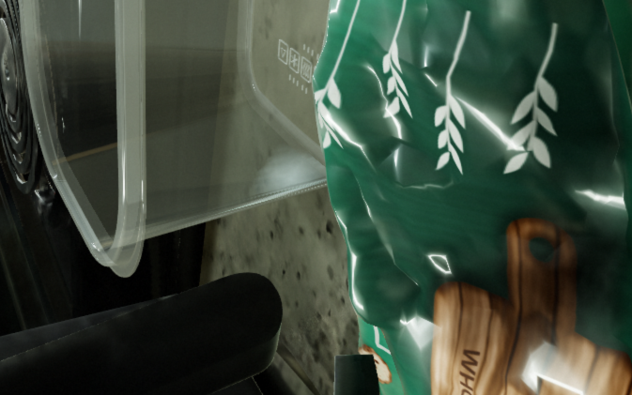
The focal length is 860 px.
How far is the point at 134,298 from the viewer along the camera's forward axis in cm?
44.2

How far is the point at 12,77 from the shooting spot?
477mm

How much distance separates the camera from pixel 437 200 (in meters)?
0.154

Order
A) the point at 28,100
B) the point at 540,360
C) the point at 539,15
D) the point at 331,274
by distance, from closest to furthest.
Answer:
1. the point at 539,15
2. the point at 540,360
3. the point at 331,274
4. the point at 28,100

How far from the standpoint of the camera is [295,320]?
0.344 metres

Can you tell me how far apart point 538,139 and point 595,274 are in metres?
0.026

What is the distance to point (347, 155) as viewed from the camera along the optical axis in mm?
169

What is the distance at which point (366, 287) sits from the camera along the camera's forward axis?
0.178m

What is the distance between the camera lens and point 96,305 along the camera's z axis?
43.3 cm

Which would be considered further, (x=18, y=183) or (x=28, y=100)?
(x=18, y=183)

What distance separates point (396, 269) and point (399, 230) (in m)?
0.011

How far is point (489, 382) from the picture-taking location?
0.165 m

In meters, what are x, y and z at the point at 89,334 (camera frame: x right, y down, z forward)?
(-0.069, 0.042, 0.268)

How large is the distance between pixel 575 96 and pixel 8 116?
1.434 feet

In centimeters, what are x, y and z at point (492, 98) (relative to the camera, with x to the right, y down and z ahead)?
(2.7, -1.5, 13.2)

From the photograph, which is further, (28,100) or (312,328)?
(28,100)

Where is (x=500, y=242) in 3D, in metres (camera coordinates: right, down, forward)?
(0.033, 0.008, 0.152)

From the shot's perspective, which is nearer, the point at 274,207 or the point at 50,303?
the point at 274,207

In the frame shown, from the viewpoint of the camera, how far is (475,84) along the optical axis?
13.4 cm

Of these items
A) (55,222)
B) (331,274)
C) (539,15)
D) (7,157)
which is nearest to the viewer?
(539,15)

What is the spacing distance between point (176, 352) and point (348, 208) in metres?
0.111

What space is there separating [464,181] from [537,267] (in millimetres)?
20

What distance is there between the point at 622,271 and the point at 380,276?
0.055 metres
